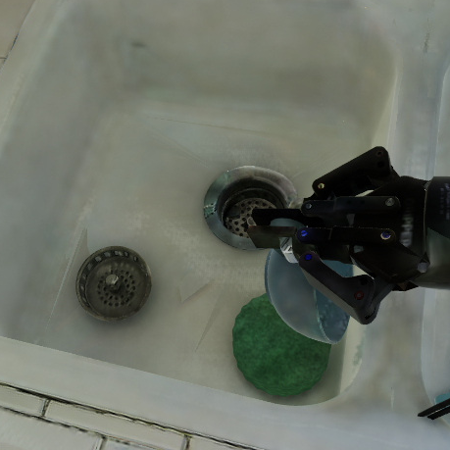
Input: The sink strainer located at (107, 290) width in cm? Roughly is fine. Answer in JSON.
Output: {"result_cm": 8}
Input: What's the distance to the sink strainer located at (107, 290) from the camera position in cm? Roughly is fine. Answer in JSON.
Output: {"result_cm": 77}
